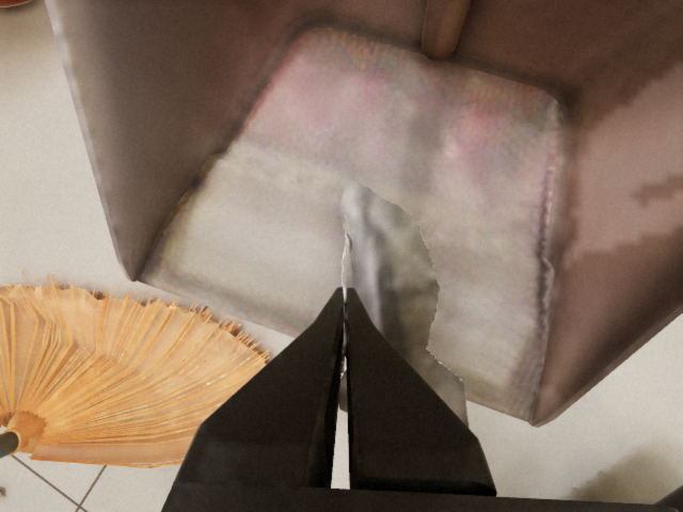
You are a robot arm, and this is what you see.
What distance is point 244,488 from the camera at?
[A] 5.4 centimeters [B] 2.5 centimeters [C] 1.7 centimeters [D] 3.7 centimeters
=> D
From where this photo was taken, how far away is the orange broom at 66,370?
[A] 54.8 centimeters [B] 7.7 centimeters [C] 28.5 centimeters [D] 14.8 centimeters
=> C
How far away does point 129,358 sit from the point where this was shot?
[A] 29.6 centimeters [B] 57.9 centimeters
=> A
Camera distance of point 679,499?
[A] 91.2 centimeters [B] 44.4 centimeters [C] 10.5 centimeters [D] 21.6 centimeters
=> D
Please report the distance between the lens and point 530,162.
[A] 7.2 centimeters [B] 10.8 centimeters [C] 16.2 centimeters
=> C
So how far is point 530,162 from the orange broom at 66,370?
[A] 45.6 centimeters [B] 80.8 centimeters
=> A
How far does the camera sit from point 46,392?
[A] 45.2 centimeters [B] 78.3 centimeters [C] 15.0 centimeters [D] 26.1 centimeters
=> D
